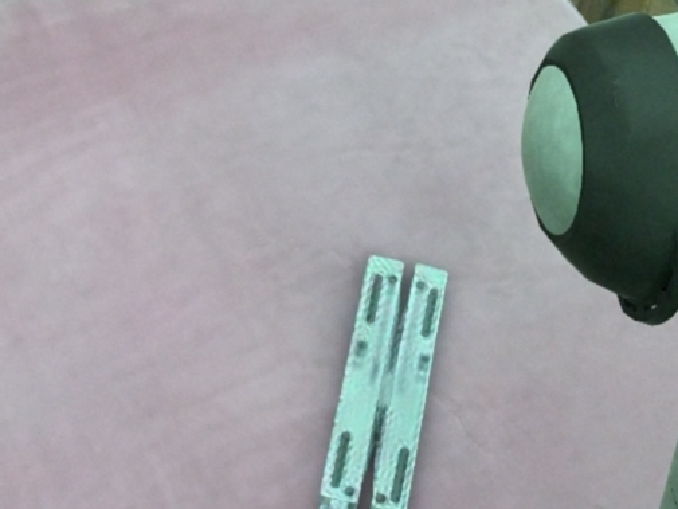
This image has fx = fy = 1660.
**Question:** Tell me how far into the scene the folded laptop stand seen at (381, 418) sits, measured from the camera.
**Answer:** approximately 126.7 centimeters

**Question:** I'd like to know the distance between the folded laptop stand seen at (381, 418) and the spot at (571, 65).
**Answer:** approximately 66.8 centimeters

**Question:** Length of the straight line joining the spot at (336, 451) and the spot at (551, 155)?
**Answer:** approximately 64.3 centimeters

